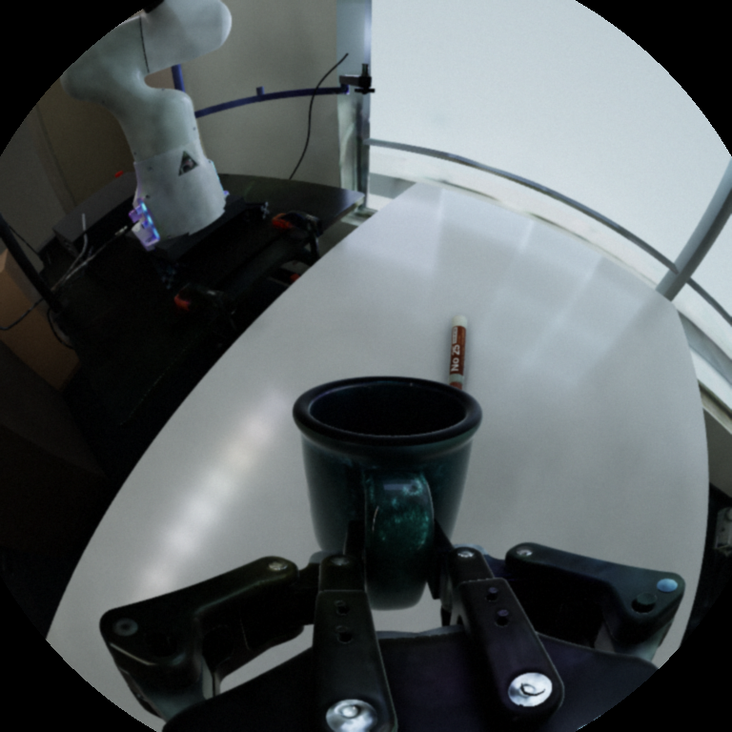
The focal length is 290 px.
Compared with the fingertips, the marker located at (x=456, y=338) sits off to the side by 9 cm right.
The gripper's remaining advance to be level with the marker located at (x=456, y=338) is 20 cm.
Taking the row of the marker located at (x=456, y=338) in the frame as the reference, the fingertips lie below it.
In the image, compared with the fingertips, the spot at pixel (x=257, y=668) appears lower.
